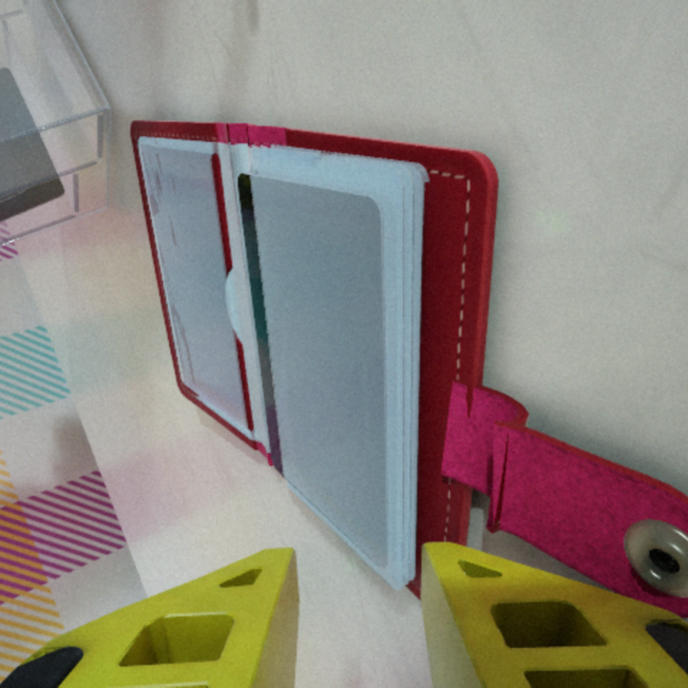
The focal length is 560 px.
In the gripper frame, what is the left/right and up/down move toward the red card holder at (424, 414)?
To line the gripper up with the red card holder at (424, 414) in its own frame, it should move 1.3cm to the right and 1.3cm up.

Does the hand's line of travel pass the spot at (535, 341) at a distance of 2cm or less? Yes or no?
no

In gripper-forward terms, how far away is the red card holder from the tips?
Around 2.7cm to go.

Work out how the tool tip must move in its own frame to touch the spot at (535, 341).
Measured from the fingertips in gripper coordinates, the spot at (535, 341) lies 2.8cm to the right, 3.5cm up and 1.2cm forward.

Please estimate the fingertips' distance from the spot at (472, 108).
About 7.6cm.

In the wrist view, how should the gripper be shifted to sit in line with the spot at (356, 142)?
0.0cm to the left and 6.4cm up should do it.

